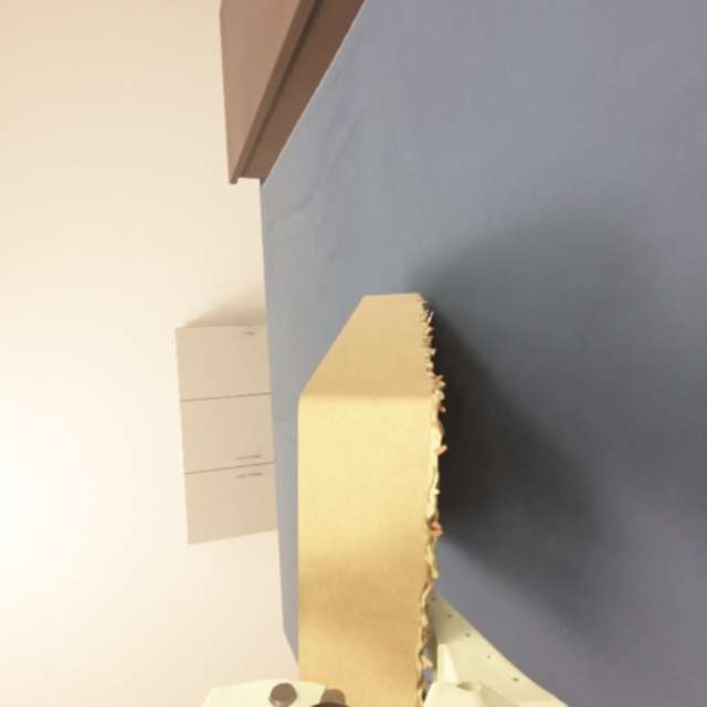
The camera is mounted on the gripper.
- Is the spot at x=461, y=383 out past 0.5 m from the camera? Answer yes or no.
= No.
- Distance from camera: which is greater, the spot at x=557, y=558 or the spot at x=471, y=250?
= spot at x=471, y=250
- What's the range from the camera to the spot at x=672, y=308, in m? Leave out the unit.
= 0.177
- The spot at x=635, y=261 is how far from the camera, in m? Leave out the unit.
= 0.189
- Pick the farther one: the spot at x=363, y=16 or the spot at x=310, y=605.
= spot at x=363, y=16
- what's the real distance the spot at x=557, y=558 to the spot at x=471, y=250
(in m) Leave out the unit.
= 0.162
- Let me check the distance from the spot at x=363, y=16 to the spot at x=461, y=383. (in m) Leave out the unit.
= 0.311
